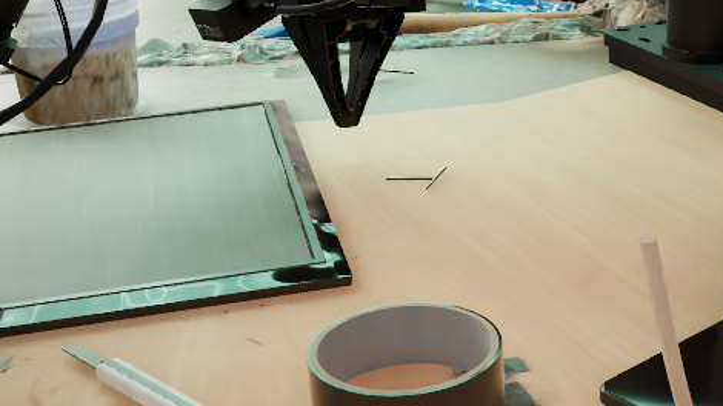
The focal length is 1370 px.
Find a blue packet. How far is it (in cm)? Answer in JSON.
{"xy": [503, 2], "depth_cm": 131.0}
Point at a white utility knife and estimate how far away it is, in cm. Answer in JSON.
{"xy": [146, 386], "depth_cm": 61.7}
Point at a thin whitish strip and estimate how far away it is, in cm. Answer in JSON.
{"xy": [666, 329], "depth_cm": 29.2}
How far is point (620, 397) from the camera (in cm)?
58.9
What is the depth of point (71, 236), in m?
0.783
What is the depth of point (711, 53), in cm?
98.9
